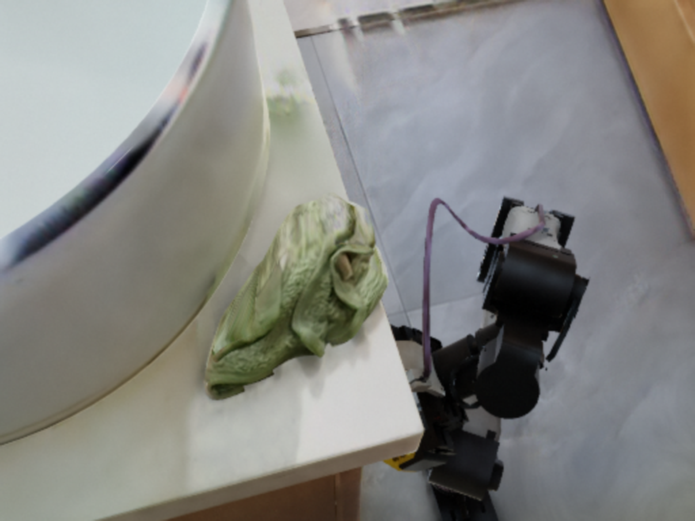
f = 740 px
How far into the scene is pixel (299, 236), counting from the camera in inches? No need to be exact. 17
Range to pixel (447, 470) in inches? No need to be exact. 34
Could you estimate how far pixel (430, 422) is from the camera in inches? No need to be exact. 29
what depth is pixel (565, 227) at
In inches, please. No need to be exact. 36
